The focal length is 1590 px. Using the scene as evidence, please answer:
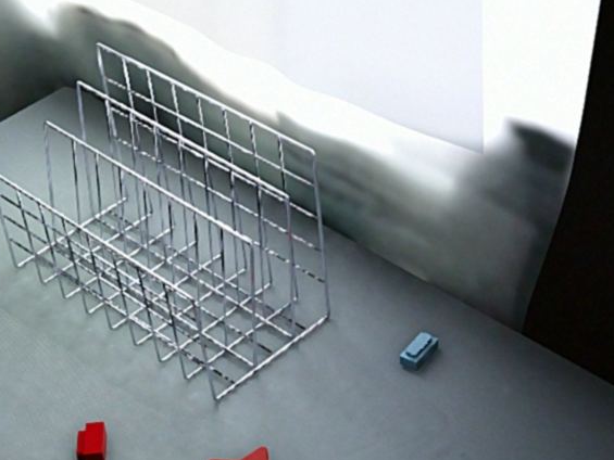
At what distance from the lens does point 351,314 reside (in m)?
1.221

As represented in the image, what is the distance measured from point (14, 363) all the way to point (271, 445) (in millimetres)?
221

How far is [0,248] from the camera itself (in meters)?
1.319

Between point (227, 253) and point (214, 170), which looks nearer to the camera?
point (227, 253)

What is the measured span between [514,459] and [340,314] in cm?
19.9

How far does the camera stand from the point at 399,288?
1.240 m

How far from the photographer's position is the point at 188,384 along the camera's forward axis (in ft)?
3.854

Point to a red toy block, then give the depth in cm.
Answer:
(86, 452), 110.8 cm

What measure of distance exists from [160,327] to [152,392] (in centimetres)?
6.9

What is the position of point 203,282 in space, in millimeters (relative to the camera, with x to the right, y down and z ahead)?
(-82, 42, 1256)

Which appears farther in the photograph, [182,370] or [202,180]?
[202,180]

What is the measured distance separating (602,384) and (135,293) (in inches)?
14.70

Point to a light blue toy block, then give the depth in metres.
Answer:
[423, 344], 1.169 metres

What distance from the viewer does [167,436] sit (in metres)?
1.134

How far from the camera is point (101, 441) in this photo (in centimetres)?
111.6

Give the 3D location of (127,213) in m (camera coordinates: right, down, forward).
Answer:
(-0.151, -0.014, 1.344)

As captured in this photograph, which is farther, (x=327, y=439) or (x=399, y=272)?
(x=399, y=272)

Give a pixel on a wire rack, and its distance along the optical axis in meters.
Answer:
(76,281), 1.229 meters

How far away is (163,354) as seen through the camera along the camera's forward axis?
1.203 meters

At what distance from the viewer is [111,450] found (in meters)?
1.128
